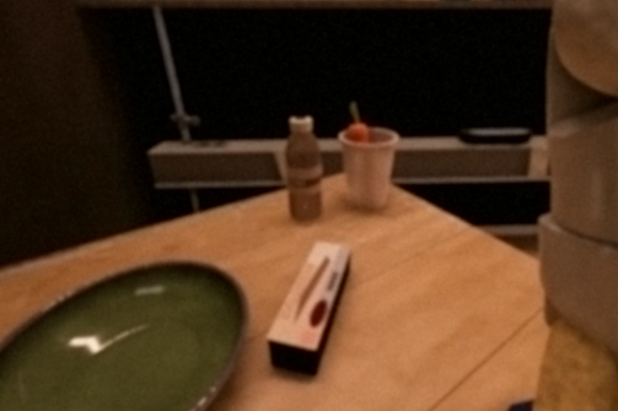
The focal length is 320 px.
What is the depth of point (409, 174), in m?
1.01
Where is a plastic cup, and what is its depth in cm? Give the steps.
Position in the image: (367, 160)
Edges: (344, 169), (390, 169)
Apparent size = 390 - 344 = 46 px
Real size ≈ 8.1 cm
Depth = focal length × real size / apparent size = 320 × 8.1 / 46 = 56.3 cm
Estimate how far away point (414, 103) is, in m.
1.06
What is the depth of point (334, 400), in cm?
27.3
